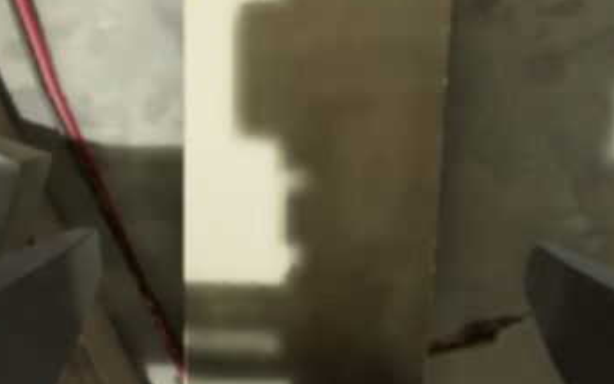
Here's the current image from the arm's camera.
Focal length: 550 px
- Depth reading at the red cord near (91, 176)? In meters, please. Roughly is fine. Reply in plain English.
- The camera sees the red cord near (91, 176) at a depth of 0.16 m.
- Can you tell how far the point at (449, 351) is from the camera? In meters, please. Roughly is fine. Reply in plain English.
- The distance from the camera to the point at (449, 351) is 0.17 m.
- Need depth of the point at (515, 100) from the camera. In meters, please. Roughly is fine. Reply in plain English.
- From where the picture was taken, the point at (515, 100) is about 0.16 m away.
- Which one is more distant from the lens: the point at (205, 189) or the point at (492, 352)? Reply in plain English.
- Of the point at (205, 189) and the point at (492, 352), the one sitting further away is the point at (492, 352).
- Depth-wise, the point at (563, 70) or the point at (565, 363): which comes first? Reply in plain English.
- Of the point at (563, 70) and the point at (565, 363), nearest the camera position is the point at (565, 363).
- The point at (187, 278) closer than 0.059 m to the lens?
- No
